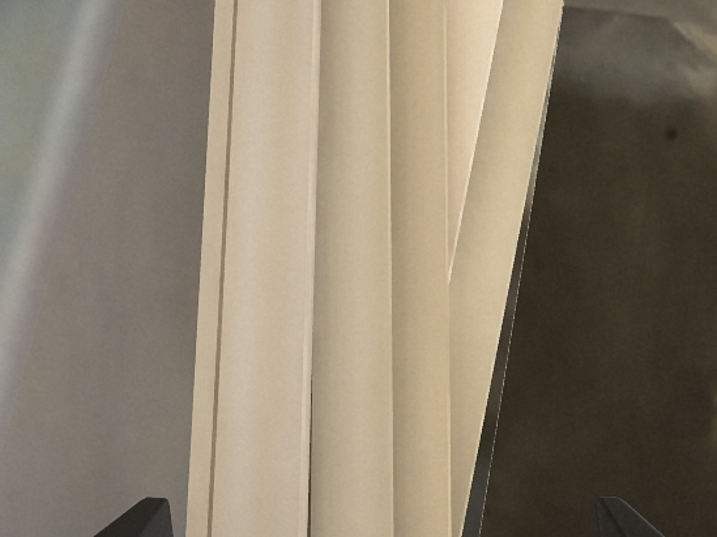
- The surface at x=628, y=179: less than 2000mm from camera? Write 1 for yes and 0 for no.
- 1
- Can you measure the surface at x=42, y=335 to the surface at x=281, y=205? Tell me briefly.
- Around 134mm.
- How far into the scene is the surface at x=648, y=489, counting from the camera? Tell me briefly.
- Approximately 1075mm.
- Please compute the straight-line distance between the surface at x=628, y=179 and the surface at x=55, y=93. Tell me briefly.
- Around 980mm.
